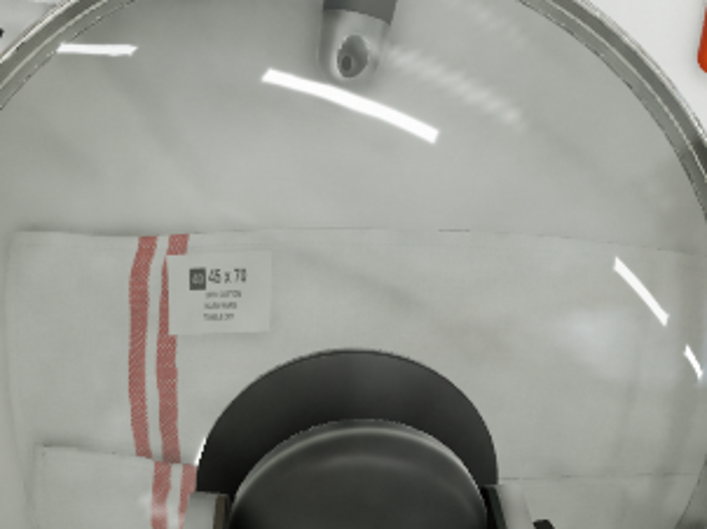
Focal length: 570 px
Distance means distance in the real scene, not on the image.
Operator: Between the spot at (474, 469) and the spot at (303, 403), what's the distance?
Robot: approximately 0.036m
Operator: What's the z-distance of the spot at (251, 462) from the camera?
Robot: approximately 0.099m
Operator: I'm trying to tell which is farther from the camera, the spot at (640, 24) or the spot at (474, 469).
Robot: the spot at (640, 24)
